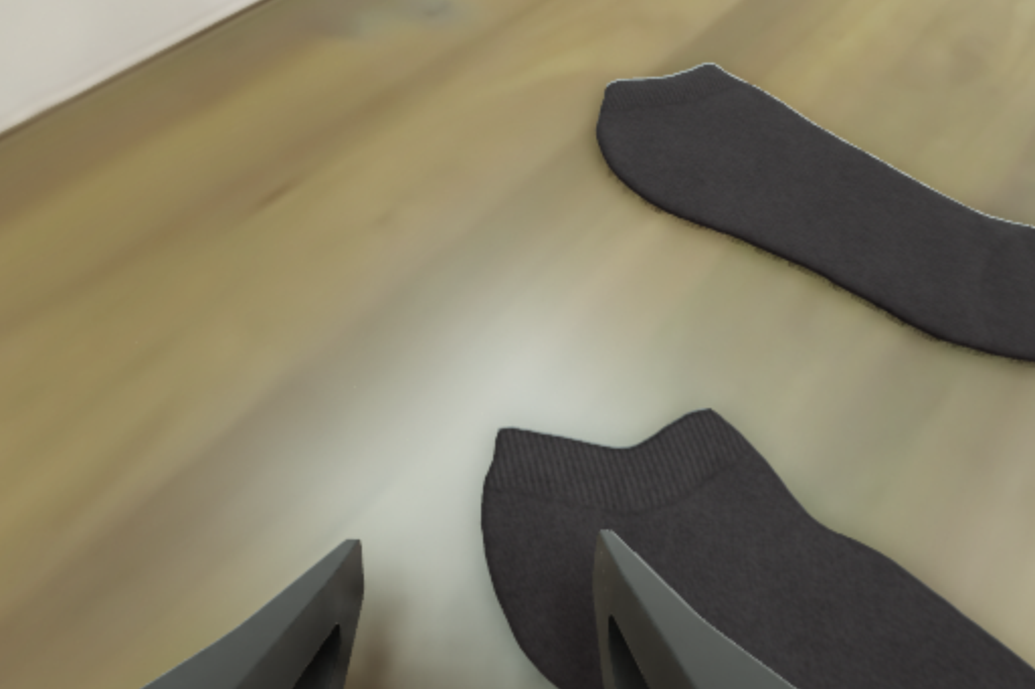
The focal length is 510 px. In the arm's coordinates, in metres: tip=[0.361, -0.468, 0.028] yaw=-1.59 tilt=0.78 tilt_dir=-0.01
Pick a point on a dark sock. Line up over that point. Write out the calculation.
Dark sock: at (819, 186)
Where the gripper would land: (485, 562)
Error right in the picture: about 0.127 m
Error up in the picture: about 0.137 m
Picture right, in the arm's axes = (cos(yaw), sin(yaw)) = (cos(-1.59), sin(-1.59)) = (-0.019, -1.000)
Picture up, in the arm's axes = (-sin(yaw), cos(yaw)) = (1.000, -0.019)
Move = error right * picture right + error up * picture up = 0.127 * (-0.019, -1.000) + 0.137 * (1.000, -0.019) = (0.135, -0.130) m
Target = tip + move = (0.361, -0.468) + (0.135, -0.130) = (0.496, -0.598) m
Distance to move = sqrt(0.135^2 + (-0.130)^2) = 0.187 m
Already lined up (within 0.02 m)? 0.187 >= 0.02, so no
